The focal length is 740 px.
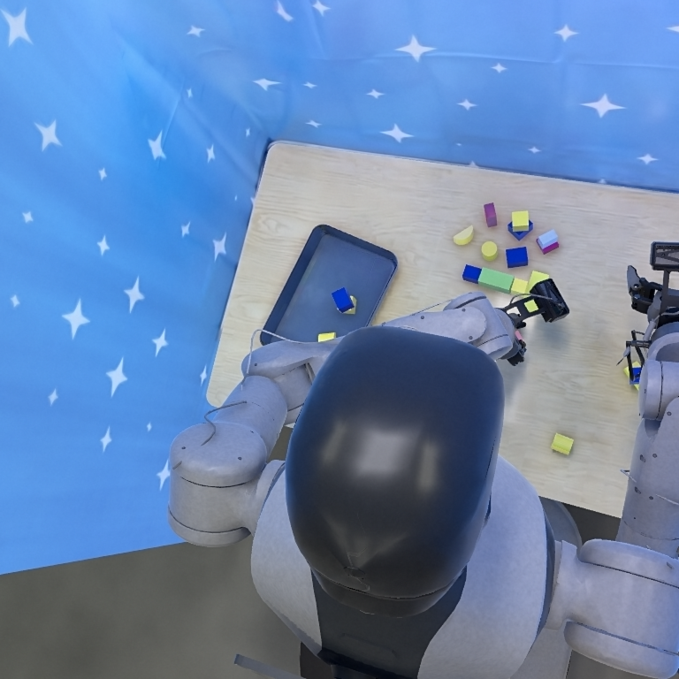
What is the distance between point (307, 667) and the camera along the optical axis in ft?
5.704

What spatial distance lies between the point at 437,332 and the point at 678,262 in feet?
1.099

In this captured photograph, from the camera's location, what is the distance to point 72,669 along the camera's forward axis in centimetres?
223.4

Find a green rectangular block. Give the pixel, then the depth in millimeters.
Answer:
[504, 282], 1365 millimeters

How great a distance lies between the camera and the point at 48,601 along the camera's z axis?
229.3 centimetres

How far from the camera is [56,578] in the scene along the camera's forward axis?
2301 mm

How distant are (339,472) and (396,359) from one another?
0.333 ft

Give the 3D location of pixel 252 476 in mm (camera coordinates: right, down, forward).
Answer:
(-102, 159, 867)

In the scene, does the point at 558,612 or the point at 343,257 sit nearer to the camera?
the point at 558,612

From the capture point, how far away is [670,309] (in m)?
1.026

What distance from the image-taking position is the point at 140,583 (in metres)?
2.234

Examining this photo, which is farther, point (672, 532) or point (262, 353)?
point (262, 353)

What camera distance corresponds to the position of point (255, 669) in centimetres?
77.0

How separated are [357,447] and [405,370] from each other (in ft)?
0.242

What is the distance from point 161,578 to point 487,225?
1.478m

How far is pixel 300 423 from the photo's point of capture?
531mm

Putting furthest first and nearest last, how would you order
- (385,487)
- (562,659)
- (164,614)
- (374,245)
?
(164,614) → (562,659) → (374,245) → (385,487)

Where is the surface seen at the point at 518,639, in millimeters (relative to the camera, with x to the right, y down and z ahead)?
(175, 294, 728)
